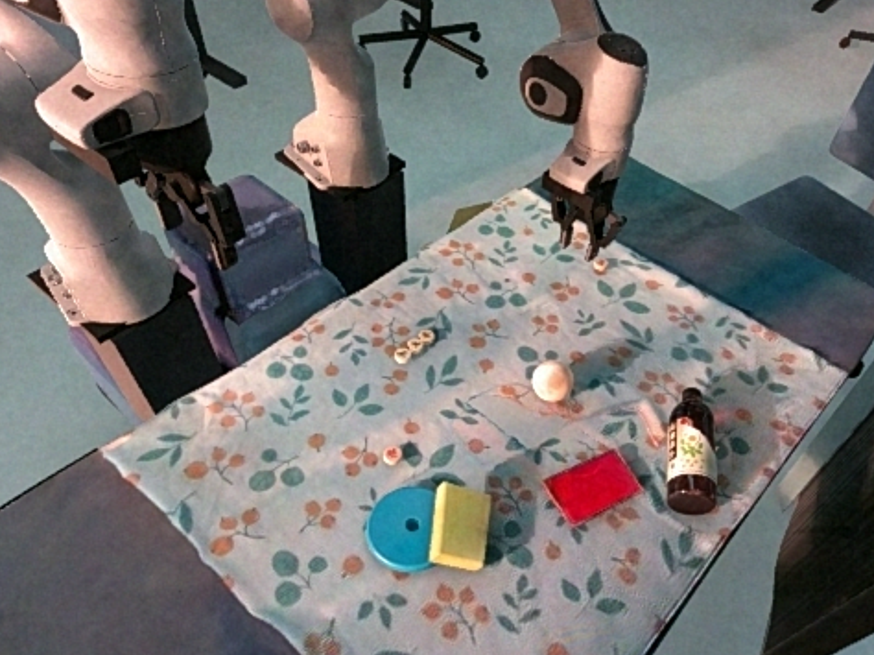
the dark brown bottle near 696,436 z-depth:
0.879 metres
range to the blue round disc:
0.829 metres
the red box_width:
0.079 metres
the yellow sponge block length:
0.101 metres
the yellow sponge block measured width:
0.069 metres
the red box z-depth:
0.886 metres
